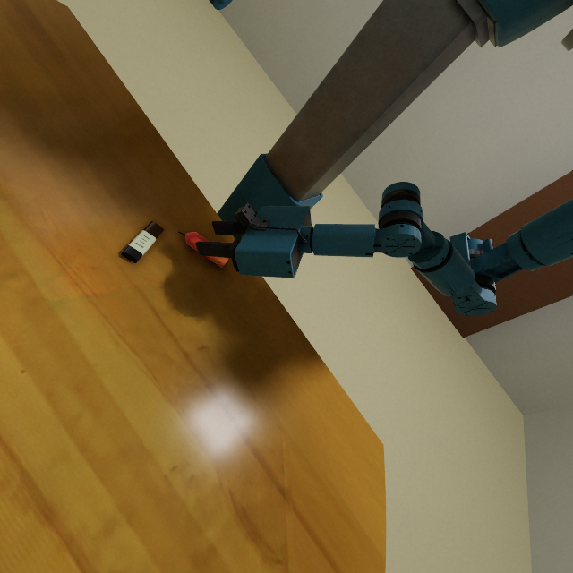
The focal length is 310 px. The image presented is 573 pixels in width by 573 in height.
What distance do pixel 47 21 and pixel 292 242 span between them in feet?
2.19

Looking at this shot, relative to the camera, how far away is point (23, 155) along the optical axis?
0.44 meters

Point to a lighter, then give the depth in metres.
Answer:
(147, 237), 0.489 metres

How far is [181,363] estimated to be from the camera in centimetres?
43.6

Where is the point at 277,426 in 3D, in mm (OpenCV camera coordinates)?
(-13, 215, 481)

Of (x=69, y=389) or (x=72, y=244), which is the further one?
(x=72, y=244)

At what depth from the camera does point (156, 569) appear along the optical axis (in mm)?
317

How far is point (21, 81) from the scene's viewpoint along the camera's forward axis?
49.9 cm

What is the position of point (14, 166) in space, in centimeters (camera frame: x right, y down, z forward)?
(-37.1, -16.4, 42.7)

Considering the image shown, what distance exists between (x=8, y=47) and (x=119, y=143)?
214 millimetres

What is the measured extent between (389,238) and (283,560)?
1.434ft

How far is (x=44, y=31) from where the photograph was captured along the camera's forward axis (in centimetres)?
58.3

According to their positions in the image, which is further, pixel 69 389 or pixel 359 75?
pixel 359 75

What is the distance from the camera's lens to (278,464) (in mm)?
452

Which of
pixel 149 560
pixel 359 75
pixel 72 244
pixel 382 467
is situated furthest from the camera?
pixel 382 467

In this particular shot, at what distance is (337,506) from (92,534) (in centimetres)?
33.1

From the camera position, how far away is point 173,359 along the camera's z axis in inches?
17.01

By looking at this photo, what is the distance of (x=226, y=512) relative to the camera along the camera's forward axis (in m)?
0.38
